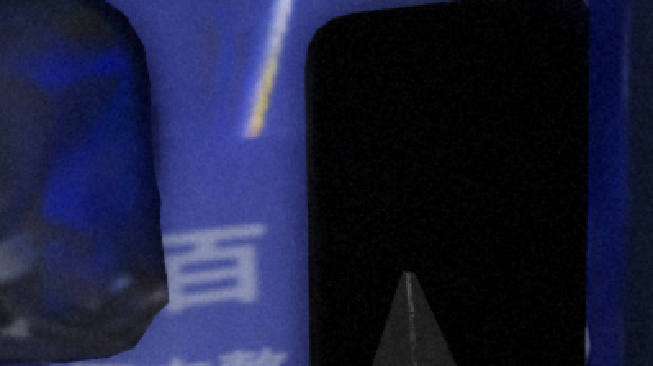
From the viewpoint of this shot, is the point at <354, 178> under 0.41 m away? Answer yes or no.
yes
How far is the point at <434, 258> located from the point at <67, 152>?
About 0.096 m.
How far back from the lens is the point at <177, 62>?
About 0.224 m.
Depth check: is the point at <229, 124> in front of the point at <17, 180> from the camera's point of view? Answer yes or no.
no
How far is the point at <17, 180> located from the point at <354, 178>?
Roughly 0.082 m in a straight line.
How far away does the point at <67, 152> sit from the point where this was shot?
It's 0.198 m away.
